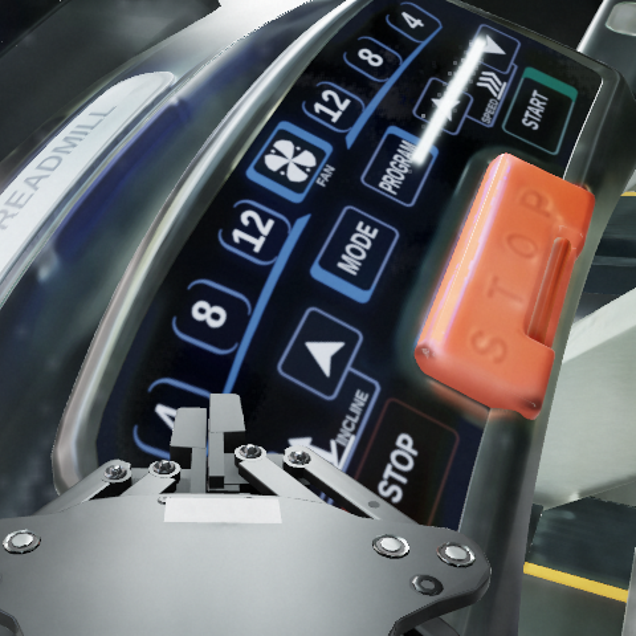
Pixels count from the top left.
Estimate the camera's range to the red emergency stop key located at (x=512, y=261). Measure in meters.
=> 0.276m.
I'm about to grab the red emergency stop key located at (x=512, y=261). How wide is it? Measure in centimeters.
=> 4.5cm.
